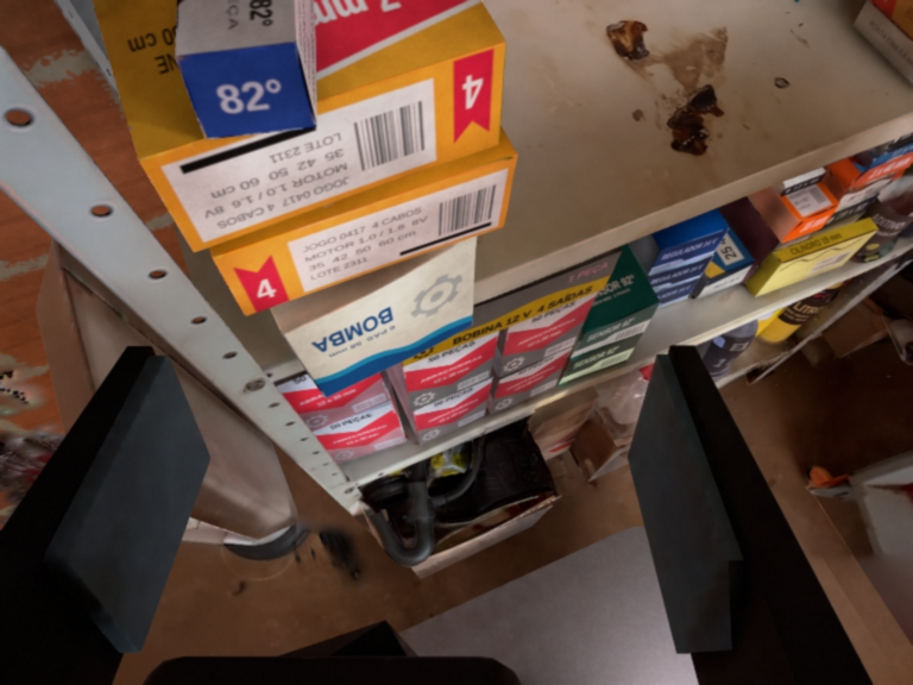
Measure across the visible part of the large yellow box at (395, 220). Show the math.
True span ≈ 13.9 cm
Edges: (229, 289), (514, 171)
Span in pixels = √((514 − 229)² + (289 − 171)²) = 308 px
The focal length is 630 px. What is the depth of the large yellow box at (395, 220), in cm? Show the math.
Depth = focal length × true span ÷ span in pixels = 630 × 13.9 ÷ 308 = 28.4 cm
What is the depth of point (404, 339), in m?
0.379
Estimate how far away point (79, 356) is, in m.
0.256
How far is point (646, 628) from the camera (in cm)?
84.4
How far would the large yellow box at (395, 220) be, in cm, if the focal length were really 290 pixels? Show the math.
Depth = focal length × true span ÷ span in pixels = 290 × 13.9 ÷ 308 = 13.1 cm
